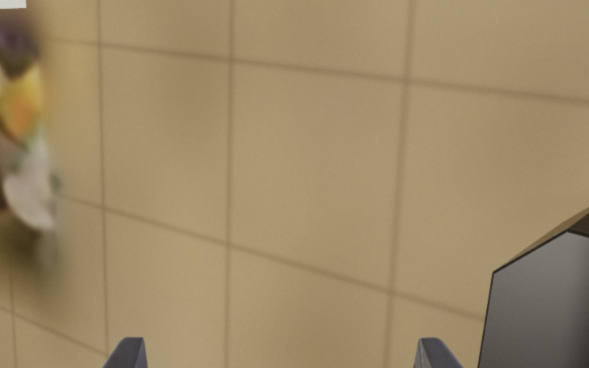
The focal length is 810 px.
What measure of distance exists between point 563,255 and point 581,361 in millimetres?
101

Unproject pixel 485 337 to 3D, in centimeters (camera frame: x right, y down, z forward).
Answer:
(18.9, 15.3, 81.4)

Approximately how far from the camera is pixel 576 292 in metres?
0.751

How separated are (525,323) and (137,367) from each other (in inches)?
28.50

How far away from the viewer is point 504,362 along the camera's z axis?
0.807 meters

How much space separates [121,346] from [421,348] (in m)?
0.043

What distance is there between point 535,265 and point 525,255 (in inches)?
0.51

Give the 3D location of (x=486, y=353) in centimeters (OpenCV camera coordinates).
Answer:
(19.1, 16.8, 81.6)

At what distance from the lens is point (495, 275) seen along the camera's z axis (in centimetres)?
79.4

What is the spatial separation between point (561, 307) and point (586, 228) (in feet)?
0.254

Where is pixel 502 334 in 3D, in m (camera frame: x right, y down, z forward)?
(0.203, 0.147, 0.802)

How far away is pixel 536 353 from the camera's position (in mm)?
786

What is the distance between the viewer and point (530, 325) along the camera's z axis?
78.4 centimetres

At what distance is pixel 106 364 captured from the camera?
110 millimetres

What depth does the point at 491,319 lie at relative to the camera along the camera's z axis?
31.73 inches

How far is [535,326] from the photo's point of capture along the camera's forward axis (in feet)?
2.562

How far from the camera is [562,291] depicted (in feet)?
2.489

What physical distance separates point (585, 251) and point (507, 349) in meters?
0.131
